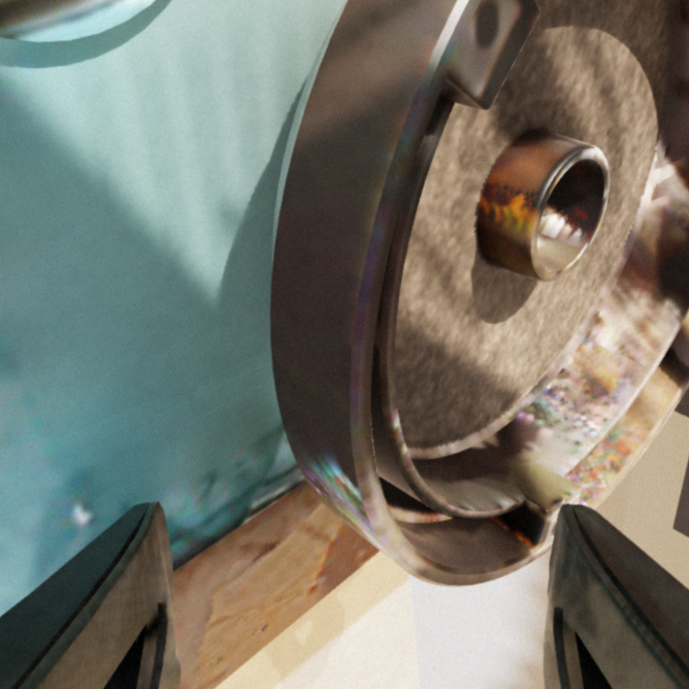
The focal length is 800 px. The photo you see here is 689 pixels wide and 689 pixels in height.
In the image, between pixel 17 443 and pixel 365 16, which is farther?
pixel 17 443

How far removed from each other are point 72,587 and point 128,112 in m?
0.093

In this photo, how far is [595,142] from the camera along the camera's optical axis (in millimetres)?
226

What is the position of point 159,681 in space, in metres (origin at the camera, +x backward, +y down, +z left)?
(-0.091, 0.039, 0.021)

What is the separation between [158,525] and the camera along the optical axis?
3.86 inches

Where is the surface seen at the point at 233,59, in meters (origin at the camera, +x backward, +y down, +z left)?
(-0.154, -0.055, 0.022)

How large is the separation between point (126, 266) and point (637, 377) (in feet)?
0.550

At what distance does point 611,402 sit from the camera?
0.250 metres

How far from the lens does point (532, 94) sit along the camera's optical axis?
19.5cm

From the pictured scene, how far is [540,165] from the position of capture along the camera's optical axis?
187 millimetres

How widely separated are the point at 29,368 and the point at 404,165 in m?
0.081

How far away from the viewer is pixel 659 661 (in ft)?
0.214

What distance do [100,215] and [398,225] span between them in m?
0.056

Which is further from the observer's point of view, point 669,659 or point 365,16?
point 365,16

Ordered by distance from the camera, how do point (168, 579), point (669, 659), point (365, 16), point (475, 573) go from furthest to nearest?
point (475, 573), point (365, 16), point (168, 579), point (669, 659)

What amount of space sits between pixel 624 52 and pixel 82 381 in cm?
16.5

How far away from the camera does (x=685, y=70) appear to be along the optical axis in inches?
9.28

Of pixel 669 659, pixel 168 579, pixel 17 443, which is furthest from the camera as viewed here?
pixel 17 443

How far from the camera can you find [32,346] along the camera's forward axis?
14.7cm

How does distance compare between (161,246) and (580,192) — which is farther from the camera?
(580,192)

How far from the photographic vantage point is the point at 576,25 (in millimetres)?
196

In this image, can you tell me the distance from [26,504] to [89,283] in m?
0.047

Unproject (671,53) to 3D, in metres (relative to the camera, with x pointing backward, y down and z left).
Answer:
(-0.233, -0.085, -0.095)
